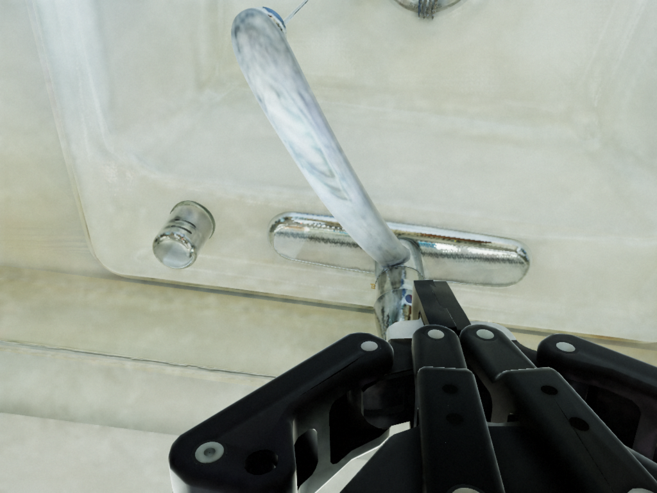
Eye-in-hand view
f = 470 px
Operator: Which sits further from the lens, the shiny cylinder @ column 187, row 228 or the surface at column 518, row 332?
Robot: surface at column 518, row 332
Operator: camera distance: the surface at column 115, row 435 less than the faucet spout @ column 352, row 205? Yes or no?
Robot: no
Operator: Give the depth of the surface at column 446, row 145 relative to the camera. Answer in inches. No need to be exact. Digits only.
Robot: 21
Operator: Find the real distance, not the image one, between the shiny cylinder @ column 187, row 228 and the faucet spout @ column 352, row 205. Answer in inches. No need to be exact. Digits only.
Robot: 7
Operator: I need to know which of the surface at column 48, row 355 and the surface at column 466, row 129 is farther from the camera.
Robot: surface at column 466, row 129
